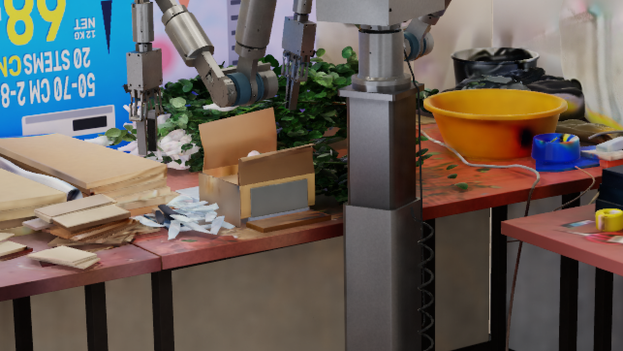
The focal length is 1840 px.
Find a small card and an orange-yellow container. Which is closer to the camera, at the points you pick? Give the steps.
Small card: at (52, 254), depth ≈ 398.6 cm
Orange-yellow container: at (495, 129), depth ≈ 482.7 cm
Comparison: 398.6 < 482.7
Closer to the camera: small card
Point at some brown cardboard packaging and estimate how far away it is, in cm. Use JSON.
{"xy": [260, 137], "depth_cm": 441.7}
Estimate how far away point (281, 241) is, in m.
4.200
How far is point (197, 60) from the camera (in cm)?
390.5
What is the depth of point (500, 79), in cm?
527.1
